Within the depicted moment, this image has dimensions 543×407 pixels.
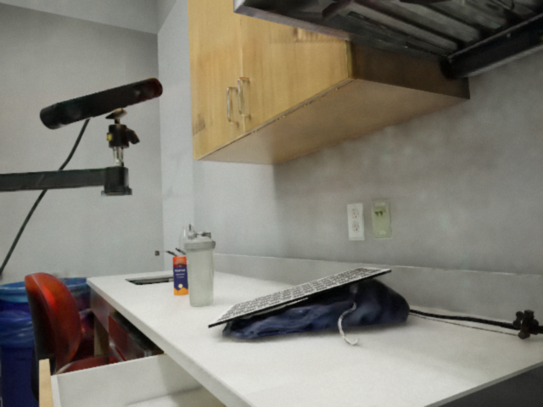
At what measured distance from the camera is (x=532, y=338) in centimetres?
71.0

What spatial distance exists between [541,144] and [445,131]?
0.732 feet

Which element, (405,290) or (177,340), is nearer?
(177,340)

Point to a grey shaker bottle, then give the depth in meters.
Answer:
(203,248), 1.173 meters

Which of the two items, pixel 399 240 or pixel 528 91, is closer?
pixel 528 91

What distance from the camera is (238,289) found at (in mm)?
1496

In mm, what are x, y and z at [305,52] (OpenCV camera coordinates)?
(73, -329, 874)

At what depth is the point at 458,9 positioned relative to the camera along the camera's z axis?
738 millimetres

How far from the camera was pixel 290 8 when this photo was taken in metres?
0.67

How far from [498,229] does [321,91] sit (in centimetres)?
48.2

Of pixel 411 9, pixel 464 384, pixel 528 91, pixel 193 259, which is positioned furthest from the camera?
pixel 193 259

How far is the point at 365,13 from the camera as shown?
0.73m

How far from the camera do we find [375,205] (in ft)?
3.86

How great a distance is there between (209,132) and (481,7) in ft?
2.92

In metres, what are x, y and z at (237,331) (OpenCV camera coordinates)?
(-0.065, 0.247, 0.778)

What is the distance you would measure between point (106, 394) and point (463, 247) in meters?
0.87

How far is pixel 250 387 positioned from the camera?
0.55m

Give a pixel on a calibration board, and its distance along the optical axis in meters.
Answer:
[265,306], 0.816 meters

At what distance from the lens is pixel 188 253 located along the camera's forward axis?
1.18m
